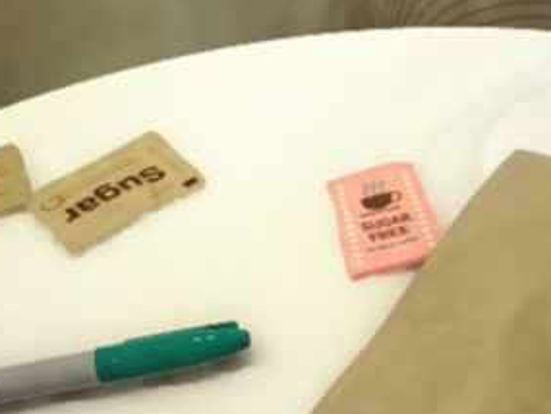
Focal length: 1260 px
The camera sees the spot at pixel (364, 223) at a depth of 46.7 cm.
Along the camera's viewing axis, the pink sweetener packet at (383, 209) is 47.0 cm out.
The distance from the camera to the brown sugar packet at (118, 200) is 50.7 cm.
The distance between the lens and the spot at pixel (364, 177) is 49.0 cm.
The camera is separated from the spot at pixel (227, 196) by 50.1 cm.
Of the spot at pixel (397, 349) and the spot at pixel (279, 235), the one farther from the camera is the spot at pixel (279, 235).
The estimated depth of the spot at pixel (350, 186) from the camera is 48.8 cm.
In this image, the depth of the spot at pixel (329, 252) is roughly 46.2 cm.
